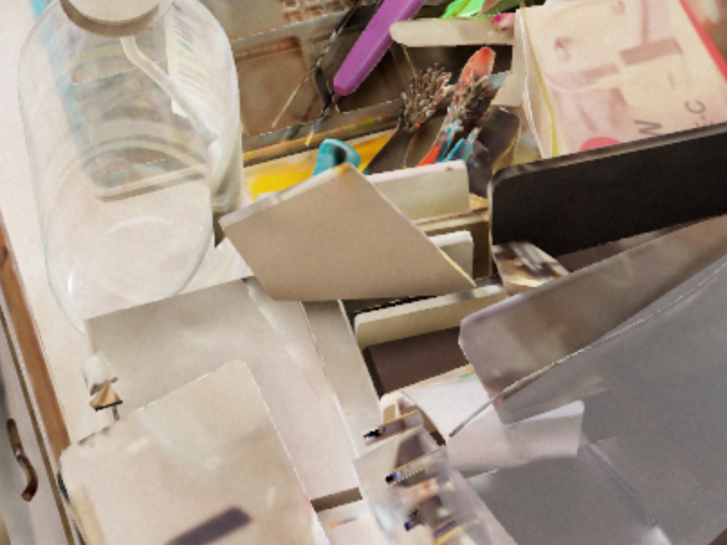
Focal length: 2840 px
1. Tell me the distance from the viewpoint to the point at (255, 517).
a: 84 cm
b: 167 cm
a: 84 cm
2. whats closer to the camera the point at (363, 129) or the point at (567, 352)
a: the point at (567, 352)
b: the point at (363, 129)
a: the point at (567, 352)
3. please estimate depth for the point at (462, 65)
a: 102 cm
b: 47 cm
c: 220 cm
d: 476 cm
a: 102 cm
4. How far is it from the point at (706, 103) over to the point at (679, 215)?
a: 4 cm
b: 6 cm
b: 6 cm
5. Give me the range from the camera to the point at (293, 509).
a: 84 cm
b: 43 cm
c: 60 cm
a: 84 cm
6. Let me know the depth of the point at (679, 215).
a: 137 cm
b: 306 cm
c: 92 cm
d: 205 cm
c: 92 cm
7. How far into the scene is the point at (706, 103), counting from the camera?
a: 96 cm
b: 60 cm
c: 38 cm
a: 96 cm
